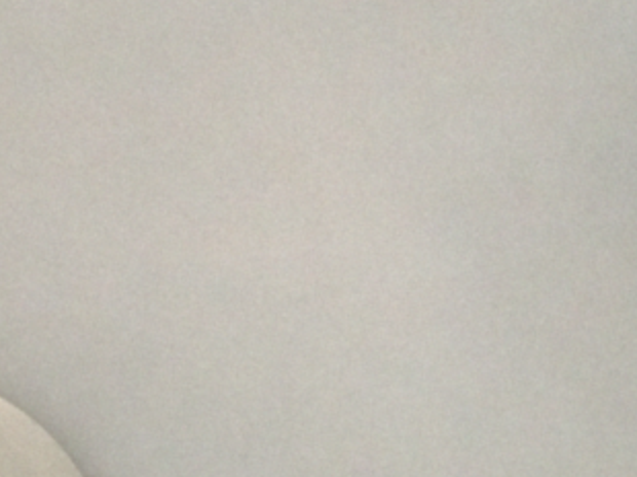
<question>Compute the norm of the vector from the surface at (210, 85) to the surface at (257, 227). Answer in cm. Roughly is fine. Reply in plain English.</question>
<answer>The actual distance between the surface at (210, 85) and the surface at (257, 227) is close to 9 cm.</answer>
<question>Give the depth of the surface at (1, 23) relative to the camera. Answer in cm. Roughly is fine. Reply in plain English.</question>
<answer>The depth of the surface at (1, 23) is 41 cm.</answer>
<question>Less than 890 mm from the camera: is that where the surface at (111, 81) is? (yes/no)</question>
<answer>yes</answer>
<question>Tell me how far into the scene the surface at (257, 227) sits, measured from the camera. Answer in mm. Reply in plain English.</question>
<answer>Relative to the camera, the surface at (257, 227) sits at a depth of 306 mm.</answer>
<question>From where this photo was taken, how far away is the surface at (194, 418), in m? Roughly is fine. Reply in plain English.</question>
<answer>The camera sees the surface at (194, 418) at a depth of 0.24 m.</answer>
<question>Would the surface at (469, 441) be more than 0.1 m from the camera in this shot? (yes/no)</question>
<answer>yes</answer>
